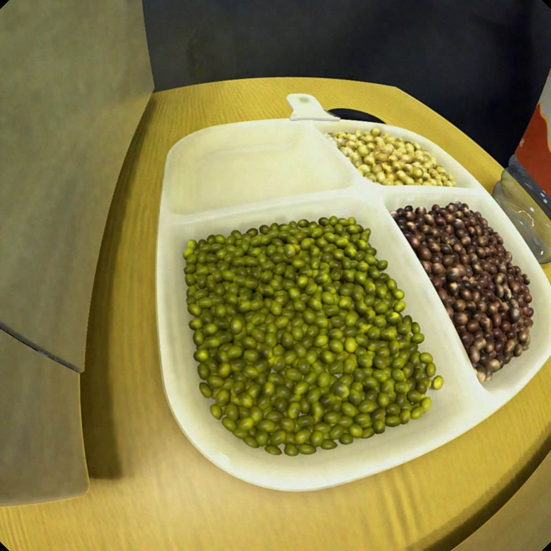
I'd like to know which is nearer the camera: pixel (225, 326) or pixel (431, 211).
Options: pixel (225, 326) | pixel (431, 211)
-> pixel (225, 326)
I'd like to know which is nearer the camera: pixel (71, 187) or pixel (174, 202).
Options: pixel (174, 202) | pixel (71, 187)
-> pixel (71, 187)
Pixel (502, 259) is how far from the camera?
Options: 0.210 m | 0.137 m | 0.089 m | 0.324 m
-> 0.089 m
How far away from the viewer does pixel (109, 71) sit?
Options: 0.023 m | 0.162 m | 0.085 m | 0.044 m
-> 0.085 m
Estimate the real-world distance between pixel (225, 326) and pixel (174, 202).
Options: 0.101 m | 0.030 m | 0.054 m
-> 0.054 m
Tell me how far into the scene pixel (386, 285) sits, measured from the camera.
Options: 0.083 m | 0.040 m
-> 0.083 m
For the log: distance between pixel (109, 71) and pixel (431, 211)?
Options: 0.280 m | 0.169 m
-> 0.169 m
